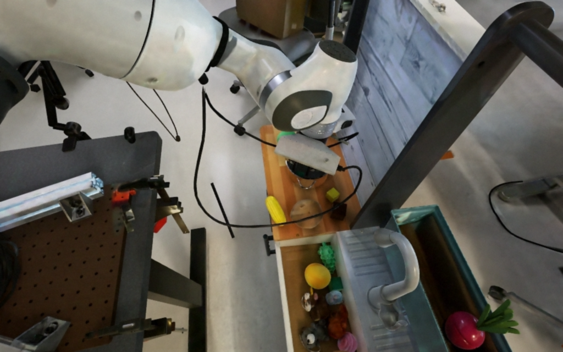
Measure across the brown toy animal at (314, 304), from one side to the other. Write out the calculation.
Real span ≈ 5.8 cm
Opposite edges: (306, 311), (325, 297)
Span in pixels = √((325 − 306)² + (311 − 297)²) = 24 px
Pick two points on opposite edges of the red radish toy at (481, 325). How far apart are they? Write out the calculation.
Real span ≈ 10.8 cm
Opposite edges: (446, 335), (512, 317)
Span in pixels = √((512 − 446)² + (335 − 317)²) = 68 px
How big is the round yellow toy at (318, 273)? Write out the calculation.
Real span ≈ 6.1 cm
Opposite edges: (309, 284), (325, 267)
Span in pixels = √((325 − 309)² + (284 − 267)²) = 23 px
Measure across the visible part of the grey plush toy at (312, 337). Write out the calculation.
Real span ≈ 6.2 cm
Opposite edges: (302, 341), (328, 332)
Span in pixels = √((328 − 302)² + (341 − 332)²) = 28 px
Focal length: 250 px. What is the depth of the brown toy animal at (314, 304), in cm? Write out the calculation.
Depth = focal length × real span / span in pixels = 250 × 5.8 / 24 = 60.4 cm
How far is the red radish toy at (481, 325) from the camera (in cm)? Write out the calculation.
Depth = focal length × real span / span in pixels = 250 × 10.8 / 68 = 39.7 cm
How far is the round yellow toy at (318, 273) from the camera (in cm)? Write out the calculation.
Depth = focal length × real span / span in pixels = 250 × 6.1 / 23 = 66.3 cm
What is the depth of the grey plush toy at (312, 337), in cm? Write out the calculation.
Depth = focal length × real span / span in pixels = 250 × 6.2 / 28 = 55.4 cm
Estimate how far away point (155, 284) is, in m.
0.680
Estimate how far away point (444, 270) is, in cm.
46.7
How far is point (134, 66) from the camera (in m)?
0.226
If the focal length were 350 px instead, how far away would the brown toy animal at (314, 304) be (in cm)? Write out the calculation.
Depth = focal length × real span / span in pixels = 350 × 5.8 / 24 = 84.6 cm
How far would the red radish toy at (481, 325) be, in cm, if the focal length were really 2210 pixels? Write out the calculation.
Depth = focal length × real span / span in pixels = 2210 × 10.8 / 68 = 351.0 cm
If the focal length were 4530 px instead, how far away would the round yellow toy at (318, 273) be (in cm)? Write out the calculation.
Depth = focal length × real span / span in pixels = 4530 × 6.1 / 23 = 1201.4 cm
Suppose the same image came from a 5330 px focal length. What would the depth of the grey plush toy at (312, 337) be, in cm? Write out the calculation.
Depth = focal length × real span / span in pixels = 5330 × 6.2 / 28 = 1180.2 cm
